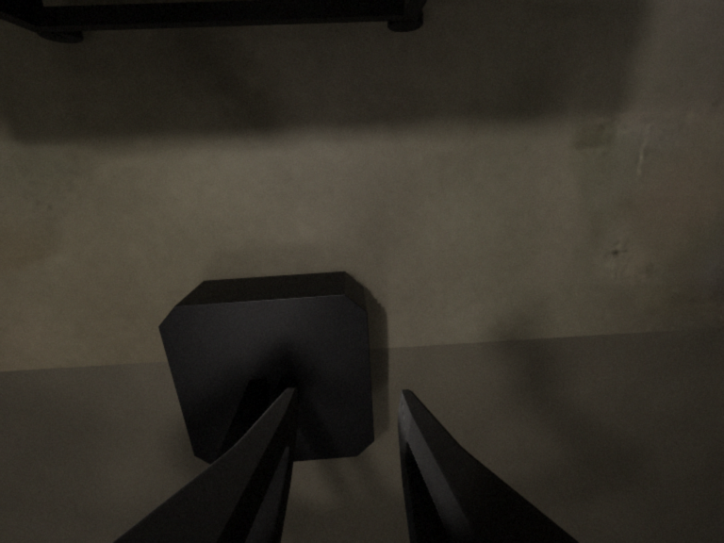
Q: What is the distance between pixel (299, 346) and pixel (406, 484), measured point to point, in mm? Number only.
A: 966
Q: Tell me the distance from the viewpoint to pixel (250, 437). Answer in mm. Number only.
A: 73
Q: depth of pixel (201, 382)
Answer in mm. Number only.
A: 1047
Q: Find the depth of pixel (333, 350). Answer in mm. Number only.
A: 1032
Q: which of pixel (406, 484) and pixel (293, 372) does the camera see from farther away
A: pixel (293, 372)
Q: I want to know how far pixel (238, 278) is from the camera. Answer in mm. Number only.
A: 1161
